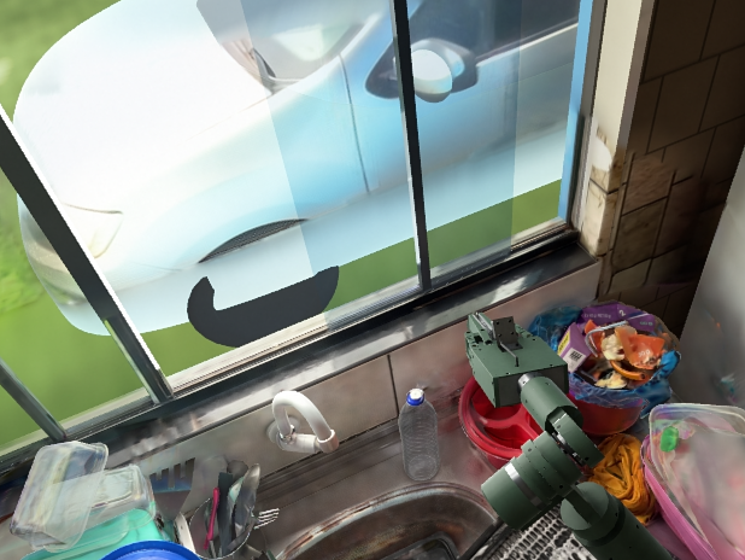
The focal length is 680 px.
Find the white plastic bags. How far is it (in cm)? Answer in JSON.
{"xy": [740, 536], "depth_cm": 97.6}
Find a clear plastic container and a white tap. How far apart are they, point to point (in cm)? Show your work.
Clear plastic container: at (37, 515), depth ≈ 89.6 cm
White tap: at (327, 441), depth ≈ 86.0 cm
Offset in the image plane ≈ 39.8 cm
Depth offset = 89.6 - 86.0 = 3.6 cm
Distance = √(offset in the image plane² + depth offset²) = √(39.8² + 3.6²) = 40.0 cm
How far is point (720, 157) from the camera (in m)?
1.118
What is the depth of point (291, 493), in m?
1.180
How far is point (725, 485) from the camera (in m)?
0.979
